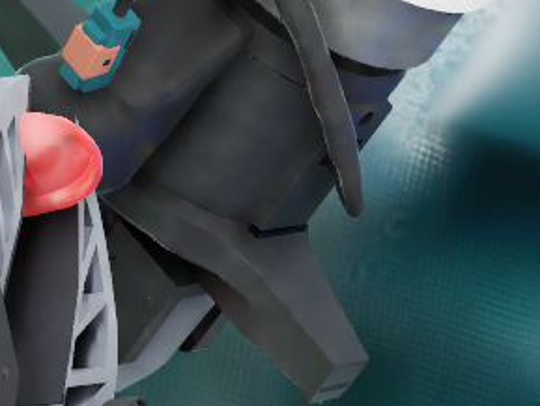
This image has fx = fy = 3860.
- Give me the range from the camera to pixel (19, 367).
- Somewhere near 81.1 centimeters.
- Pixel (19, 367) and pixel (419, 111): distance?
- It comes to 36.1 centimeters.
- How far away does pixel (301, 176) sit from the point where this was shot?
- Its depth is about 98.7 centimeters.
